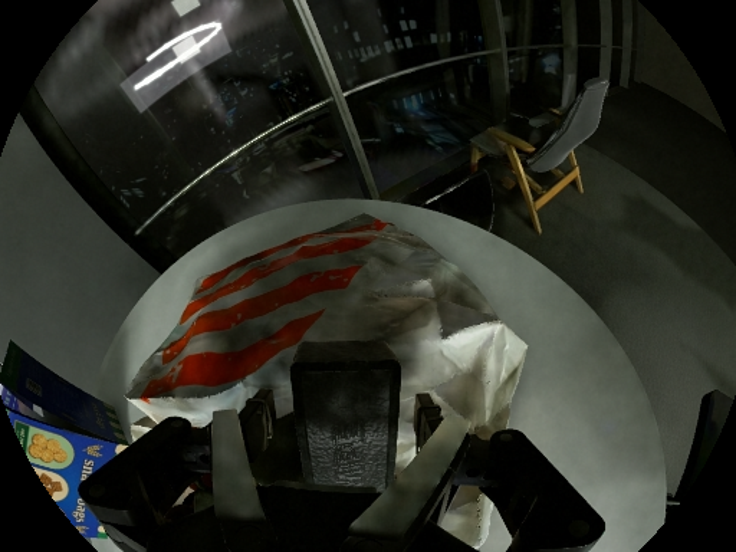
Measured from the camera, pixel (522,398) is 17.0 centimeters away.
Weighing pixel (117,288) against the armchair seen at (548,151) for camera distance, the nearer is pixel (117,288).
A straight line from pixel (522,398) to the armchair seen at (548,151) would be 149.8 centimeters long.
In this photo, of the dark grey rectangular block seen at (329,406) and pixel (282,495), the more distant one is the dark grey rectangular block seen at (329,406).
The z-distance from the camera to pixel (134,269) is 104.5 centimeters.
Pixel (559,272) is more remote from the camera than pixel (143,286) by 21.7 centimeters.
